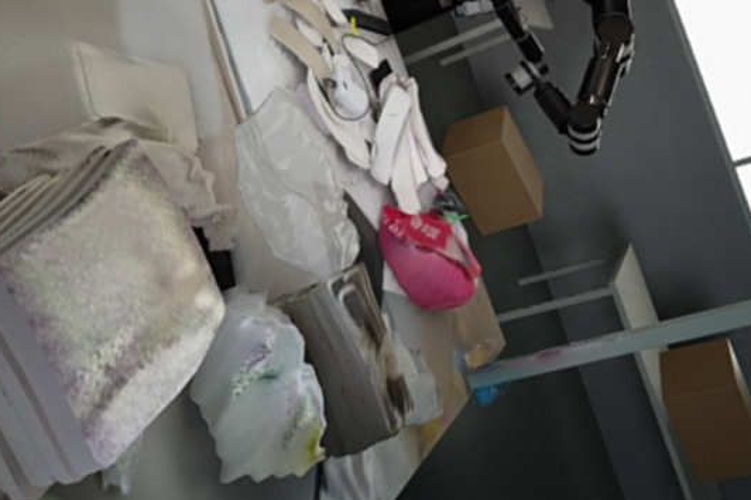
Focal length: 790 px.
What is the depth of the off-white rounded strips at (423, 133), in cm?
199.1
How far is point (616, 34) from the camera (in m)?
2.078
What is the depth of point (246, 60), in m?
1.531
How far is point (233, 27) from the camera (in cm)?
152.8
